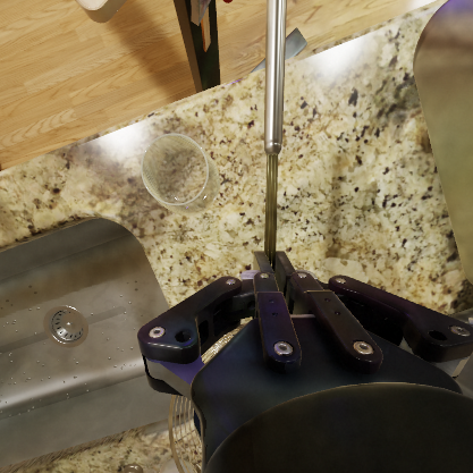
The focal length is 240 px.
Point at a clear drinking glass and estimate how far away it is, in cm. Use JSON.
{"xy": [172, 170], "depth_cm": 32.9}
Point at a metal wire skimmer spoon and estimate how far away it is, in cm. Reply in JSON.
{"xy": [272, 108], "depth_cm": 14.4}
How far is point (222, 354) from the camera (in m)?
0.08
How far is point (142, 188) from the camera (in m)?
0.34
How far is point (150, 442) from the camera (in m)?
0.42
